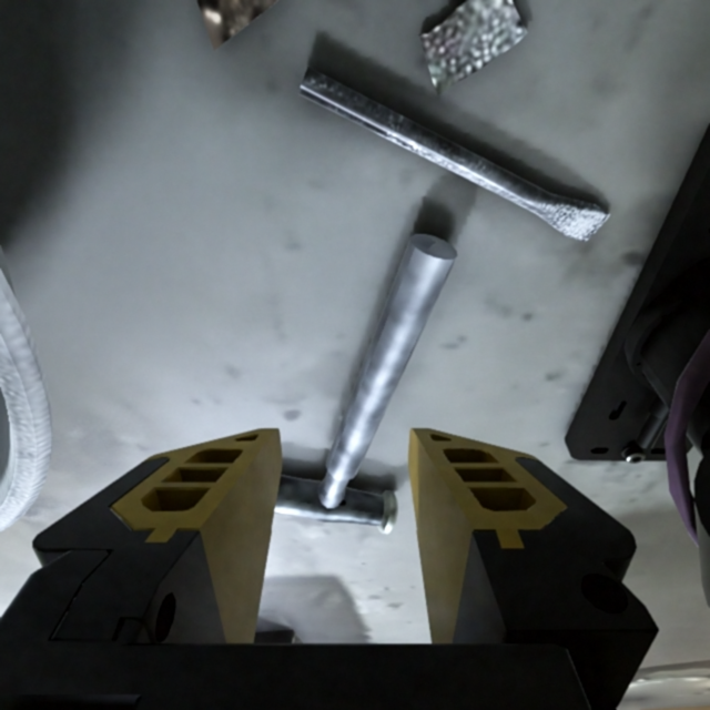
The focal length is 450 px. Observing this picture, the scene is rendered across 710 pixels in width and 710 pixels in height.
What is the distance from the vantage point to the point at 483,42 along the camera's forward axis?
14.7cm

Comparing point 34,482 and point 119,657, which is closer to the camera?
point 119,657

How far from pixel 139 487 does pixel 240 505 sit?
0.020m

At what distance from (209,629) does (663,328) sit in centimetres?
20.5

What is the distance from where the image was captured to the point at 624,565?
0.068 m

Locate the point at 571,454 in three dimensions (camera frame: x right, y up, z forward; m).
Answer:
(0.130, -0.060, 0.270)

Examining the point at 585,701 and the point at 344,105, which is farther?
the point at 344,105

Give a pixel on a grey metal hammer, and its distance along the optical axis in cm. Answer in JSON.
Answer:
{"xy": [399, 314], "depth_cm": 19.8}

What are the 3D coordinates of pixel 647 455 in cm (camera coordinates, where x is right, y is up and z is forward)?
(17.5, -6.0, 26.9)

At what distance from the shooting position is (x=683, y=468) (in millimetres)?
170

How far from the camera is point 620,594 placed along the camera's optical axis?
0.064 m

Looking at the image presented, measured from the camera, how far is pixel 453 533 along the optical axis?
3.36 inches

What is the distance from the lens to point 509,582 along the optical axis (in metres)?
0.064

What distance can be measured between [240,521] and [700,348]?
0.175 metres

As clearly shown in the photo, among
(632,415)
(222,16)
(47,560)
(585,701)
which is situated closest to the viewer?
(585,701)

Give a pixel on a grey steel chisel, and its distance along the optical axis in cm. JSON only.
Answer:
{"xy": [558, 215], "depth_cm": 18.1}

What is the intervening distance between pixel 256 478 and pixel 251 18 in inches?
5.49

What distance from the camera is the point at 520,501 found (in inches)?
3.54

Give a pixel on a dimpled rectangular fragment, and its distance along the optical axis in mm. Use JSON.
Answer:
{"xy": [480, 19], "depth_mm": 143}

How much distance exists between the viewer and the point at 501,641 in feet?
0.197
